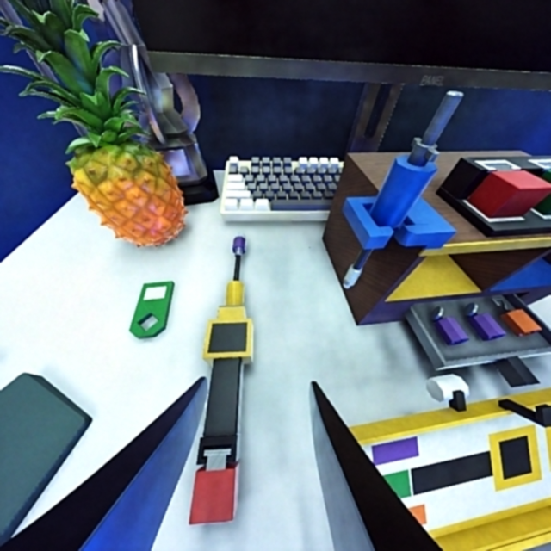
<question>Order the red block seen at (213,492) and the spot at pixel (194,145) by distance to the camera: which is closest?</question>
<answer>red block seen at (213,492)</answer>
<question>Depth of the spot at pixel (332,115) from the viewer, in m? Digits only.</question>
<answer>0.366</answer>
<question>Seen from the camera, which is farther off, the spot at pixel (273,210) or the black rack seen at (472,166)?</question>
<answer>spot at pixel (273,210)</answer>
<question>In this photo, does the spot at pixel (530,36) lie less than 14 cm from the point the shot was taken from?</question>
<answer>no</answer>
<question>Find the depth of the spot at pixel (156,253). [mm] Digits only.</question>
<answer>276</answer>
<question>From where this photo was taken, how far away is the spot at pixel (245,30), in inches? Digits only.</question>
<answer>7.3</answer>
